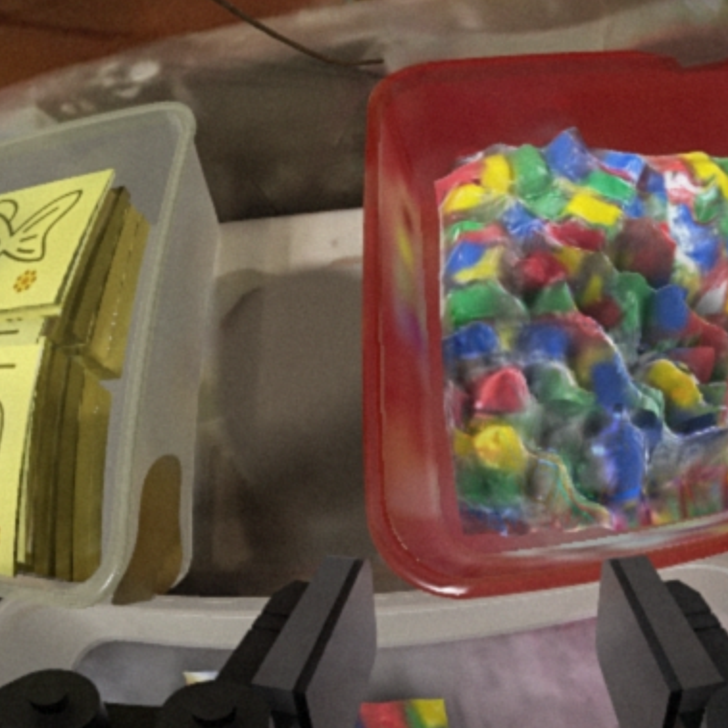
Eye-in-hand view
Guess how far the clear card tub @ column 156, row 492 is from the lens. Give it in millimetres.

176 millimetres

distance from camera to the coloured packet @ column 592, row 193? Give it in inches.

8.1 inches

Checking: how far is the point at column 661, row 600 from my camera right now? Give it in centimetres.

6.9 centimetres

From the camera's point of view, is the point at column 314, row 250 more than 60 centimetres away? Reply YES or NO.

NO

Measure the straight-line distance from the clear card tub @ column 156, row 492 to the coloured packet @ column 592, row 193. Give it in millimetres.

196 millimetres

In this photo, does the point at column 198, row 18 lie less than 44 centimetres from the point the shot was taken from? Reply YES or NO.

YES

